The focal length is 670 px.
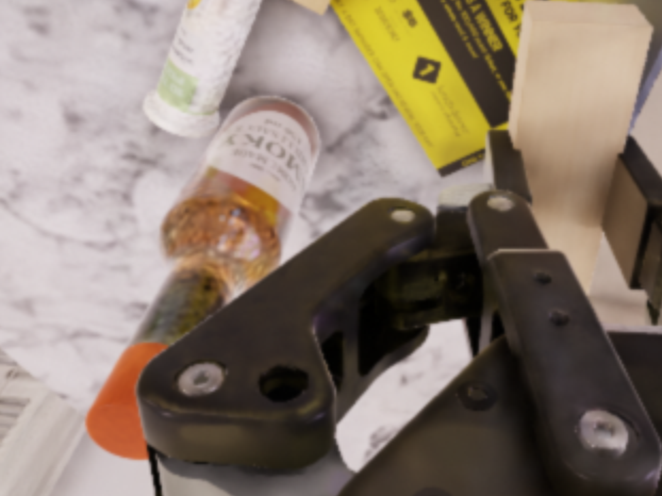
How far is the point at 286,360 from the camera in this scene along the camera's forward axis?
88 millimetres

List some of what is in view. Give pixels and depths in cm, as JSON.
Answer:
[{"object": "brown sauce bottle", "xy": [279, 154], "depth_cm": 29.5}]

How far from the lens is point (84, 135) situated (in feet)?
1.204

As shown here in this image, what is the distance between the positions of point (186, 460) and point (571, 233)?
0.357 ft

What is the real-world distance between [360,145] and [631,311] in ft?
0.589

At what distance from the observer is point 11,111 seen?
365mm

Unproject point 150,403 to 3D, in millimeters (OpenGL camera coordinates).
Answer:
(-20, -17, -85)

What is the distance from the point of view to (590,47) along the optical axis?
129 mm

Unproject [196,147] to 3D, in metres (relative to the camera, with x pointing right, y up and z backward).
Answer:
(-0.069, 0.054, -0.360)

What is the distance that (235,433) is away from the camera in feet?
0.271

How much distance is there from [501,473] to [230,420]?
0.031 metres

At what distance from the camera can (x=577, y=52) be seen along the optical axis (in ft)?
0.427

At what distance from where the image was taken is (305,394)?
8.4cm

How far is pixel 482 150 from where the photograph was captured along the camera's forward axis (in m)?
0.324
